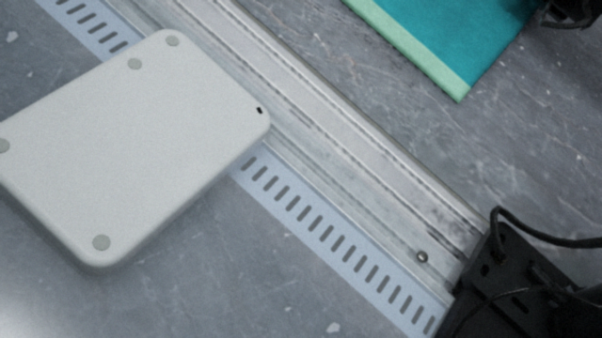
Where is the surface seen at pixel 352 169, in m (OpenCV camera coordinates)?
(0.041, 0.000, 0.434)

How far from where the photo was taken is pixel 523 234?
1.539ft

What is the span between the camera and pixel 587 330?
371 millimetres

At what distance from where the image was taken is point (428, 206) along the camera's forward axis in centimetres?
44.5

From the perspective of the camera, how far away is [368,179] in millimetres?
447

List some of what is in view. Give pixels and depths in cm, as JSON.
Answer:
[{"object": "white case", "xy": [108, 192], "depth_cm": 32.2}]

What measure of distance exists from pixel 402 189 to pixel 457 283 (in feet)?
0.277

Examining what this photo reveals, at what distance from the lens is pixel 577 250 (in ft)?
1.587

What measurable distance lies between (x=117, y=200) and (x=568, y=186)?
0.414 m

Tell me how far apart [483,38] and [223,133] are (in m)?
0.338

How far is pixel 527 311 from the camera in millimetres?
401

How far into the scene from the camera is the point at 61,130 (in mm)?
330

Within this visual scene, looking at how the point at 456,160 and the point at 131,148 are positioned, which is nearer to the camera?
the point at 131,148

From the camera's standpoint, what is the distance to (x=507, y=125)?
1.739 feet

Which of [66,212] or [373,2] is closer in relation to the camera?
[66,212]

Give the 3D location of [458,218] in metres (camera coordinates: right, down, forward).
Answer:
(0.133, 0.042, 0.460)

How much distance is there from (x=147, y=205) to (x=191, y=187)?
3.0cm

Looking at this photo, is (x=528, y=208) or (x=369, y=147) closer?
(x=369, y=147)
